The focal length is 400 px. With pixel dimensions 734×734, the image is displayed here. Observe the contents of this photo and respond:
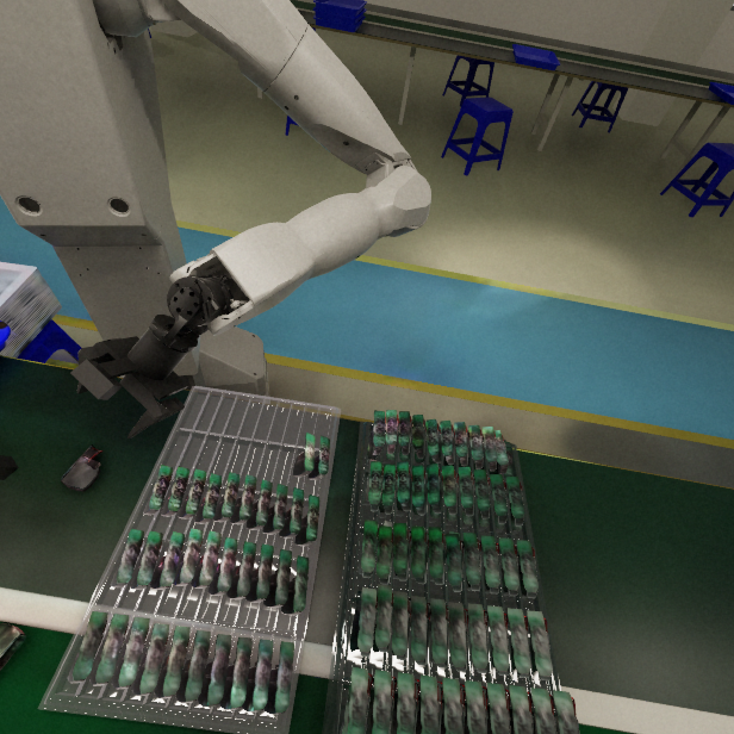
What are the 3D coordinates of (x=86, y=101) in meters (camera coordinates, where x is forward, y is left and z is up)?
(0.509, 0.357, 0.338)

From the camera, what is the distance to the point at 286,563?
0.638m

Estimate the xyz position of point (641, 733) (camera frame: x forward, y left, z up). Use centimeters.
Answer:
(59.9, -40.2, -53.6)

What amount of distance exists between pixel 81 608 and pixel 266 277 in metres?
0.567

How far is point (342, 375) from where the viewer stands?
1.870 meters

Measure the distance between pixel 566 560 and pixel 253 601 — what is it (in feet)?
1.822

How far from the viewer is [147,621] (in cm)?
57.1

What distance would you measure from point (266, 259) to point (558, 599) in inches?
28.98

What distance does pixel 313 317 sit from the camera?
2.090m

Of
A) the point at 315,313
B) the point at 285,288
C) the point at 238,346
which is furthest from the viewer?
the point at 315,313

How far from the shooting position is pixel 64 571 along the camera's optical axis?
63.5 centimetres

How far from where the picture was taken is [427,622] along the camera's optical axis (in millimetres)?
564

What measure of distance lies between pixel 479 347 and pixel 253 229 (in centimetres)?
173.4

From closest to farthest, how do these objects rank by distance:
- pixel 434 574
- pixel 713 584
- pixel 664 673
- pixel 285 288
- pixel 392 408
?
1. pixel 285 288
2. pixel 434 574
3. pixel 664 673
4. pixel 713 584
5. pixel 392 408

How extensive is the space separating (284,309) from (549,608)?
174.4 cm

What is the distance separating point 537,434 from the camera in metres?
1.804

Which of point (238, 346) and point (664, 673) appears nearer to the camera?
point (664, 673)

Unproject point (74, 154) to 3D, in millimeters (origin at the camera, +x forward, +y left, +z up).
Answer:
(551, 403, 293)

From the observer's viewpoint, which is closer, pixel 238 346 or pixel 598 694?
pixel 598 694

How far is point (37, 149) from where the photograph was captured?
53.8 centimetres

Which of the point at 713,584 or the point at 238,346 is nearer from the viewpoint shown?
the point at 713,584

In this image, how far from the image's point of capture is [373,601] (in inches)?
22.57

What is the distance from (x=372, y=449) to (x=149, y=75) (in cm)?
80.4
